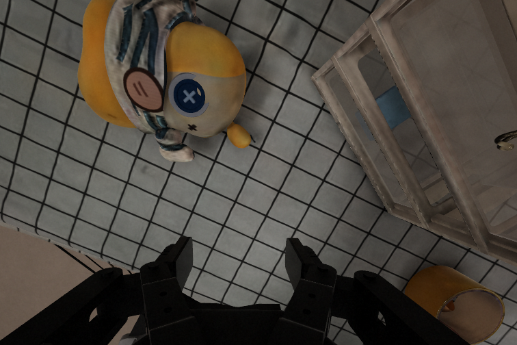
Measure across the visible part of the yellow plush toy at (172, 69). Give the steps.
Physical span ≈ 15.2 cm
Edge pixels: (82, 95), (238, 51)
Apparent span = √((238 - 82)² + (95 - 51)²) = 162 px
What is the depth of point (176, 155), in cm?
24.5
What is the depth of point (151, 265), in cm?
10.4
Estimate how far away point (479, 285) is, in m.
0.288
